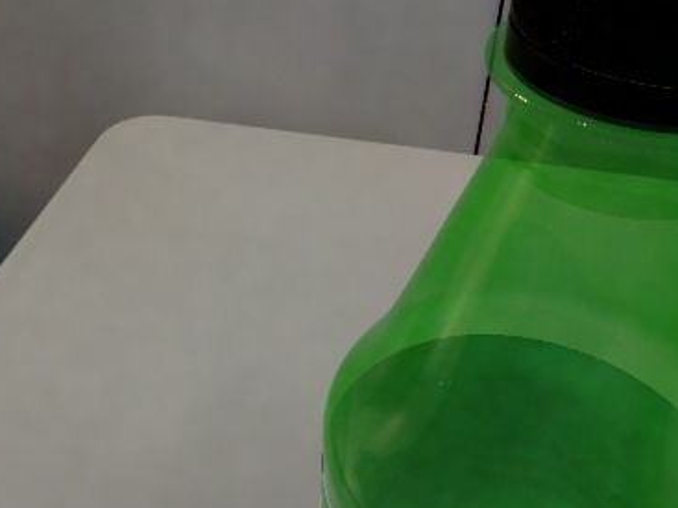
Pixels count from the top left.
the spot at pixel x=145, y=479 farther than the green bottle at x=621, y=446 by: 21.9 cm
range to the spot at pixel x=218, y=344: 38.0 cm
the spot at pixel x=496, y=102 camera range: 49.4 cm
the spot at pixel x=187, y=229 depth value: 44.3 cm
